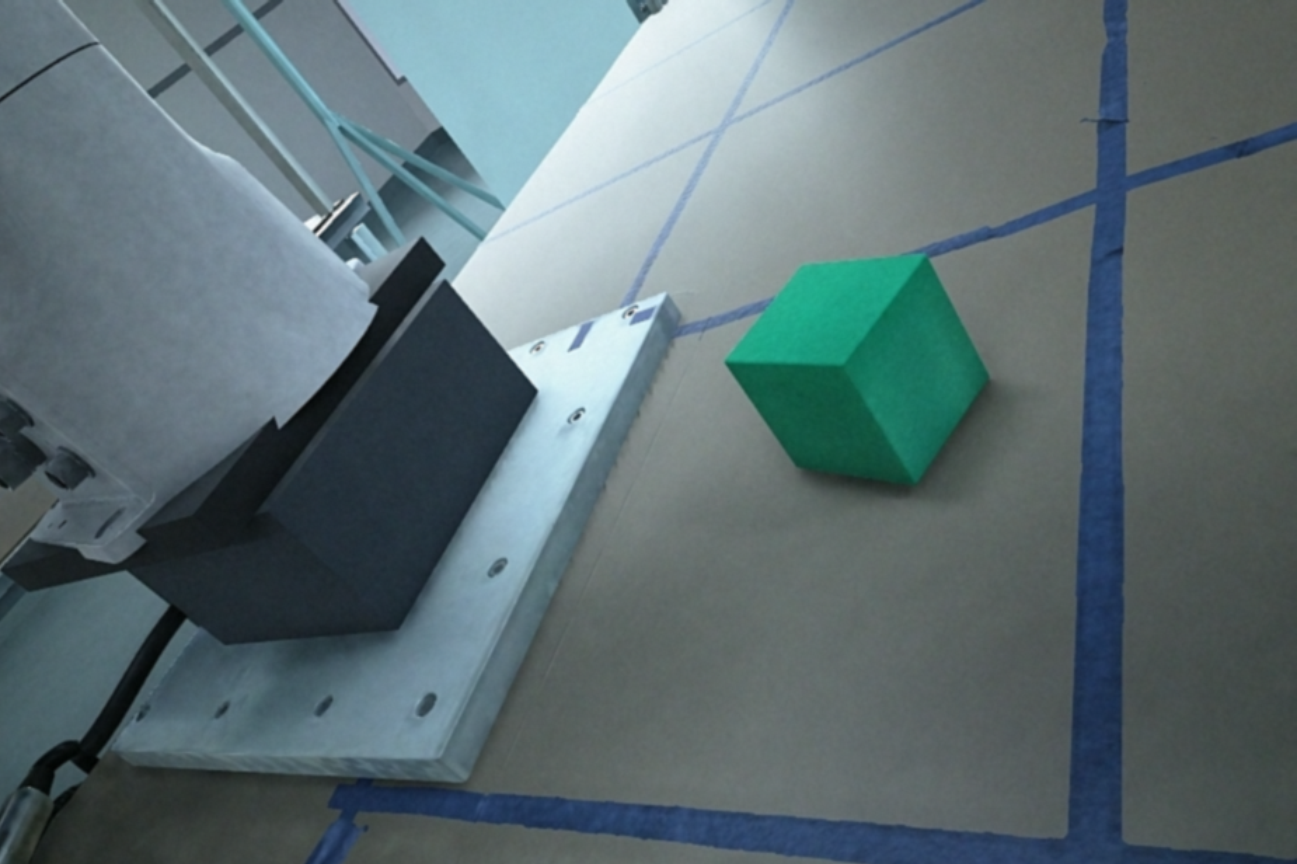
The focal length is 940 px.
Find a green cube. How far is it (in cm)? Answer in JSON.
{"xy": [896, 342], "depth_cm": 27.0}
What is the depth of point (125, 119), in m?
0.343
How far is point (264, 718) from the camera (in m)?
0.388
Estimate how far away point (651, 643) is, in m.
0.303
